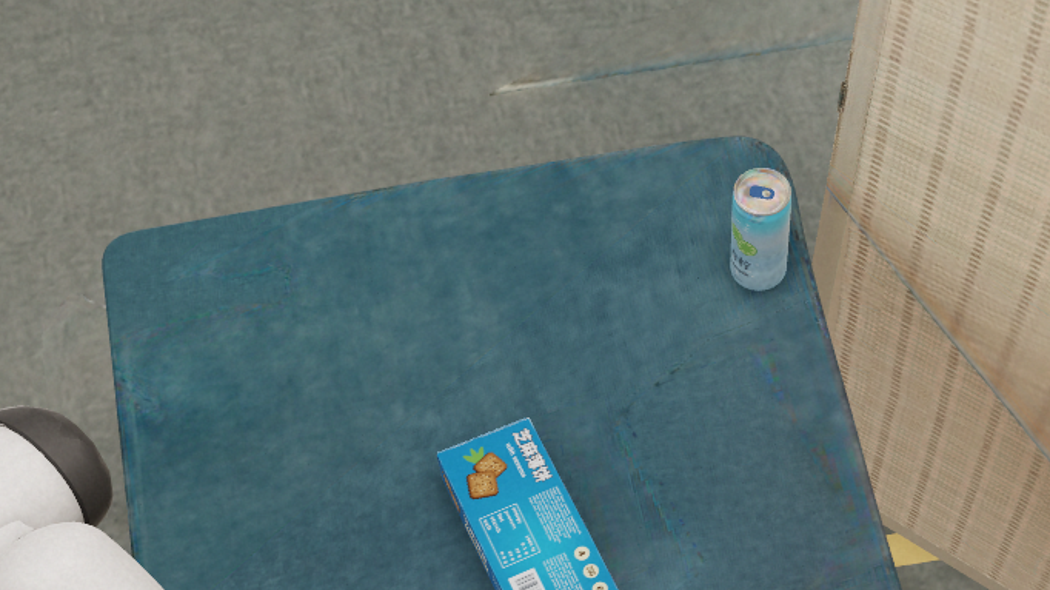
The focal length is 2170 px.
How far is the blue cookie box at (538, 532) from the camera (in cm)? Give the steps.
Actual span ≈ 10.0 cm
Edges: (482, 561), (578, 513)
Apparent span = √((578 - 482)² + (561 - 513)²) = 107 px
Depth = focal length × actual span / apparent span = 2170 × 10.0 / 107 = 202.8 cm
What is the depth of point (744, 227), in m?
2.108
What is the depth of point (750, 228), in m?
2.105
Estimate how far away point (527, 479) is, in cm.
204.6
